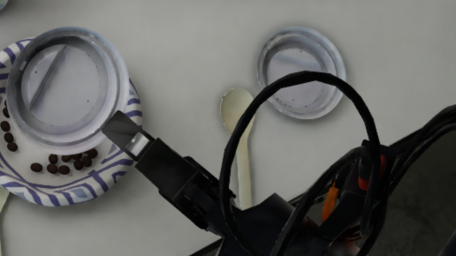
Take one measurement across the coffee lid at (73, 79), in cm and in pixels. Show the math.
Actual size ~ 9.4 cm
Opposite edges: (29, 143), (104, 37)
Size in pixels = sqrt((104 - 29)**2 + (143 - 37)**2) = 130 px
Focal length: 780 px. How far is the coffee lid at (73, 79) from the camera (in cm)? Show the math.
Distance = focal length * actual size / size in pixels = 780 * 9.4 / 130 = 56.4 cm
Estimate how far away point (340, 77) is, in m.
0.774
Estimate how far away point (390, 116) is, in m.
0.794
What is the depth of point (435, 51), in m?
0.824
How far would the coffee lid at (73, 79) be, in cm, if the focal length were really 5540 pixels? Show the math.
Distance = focal length * actual size / size in pixels = 5540 * 9.4 / 130 = 400.6 cm
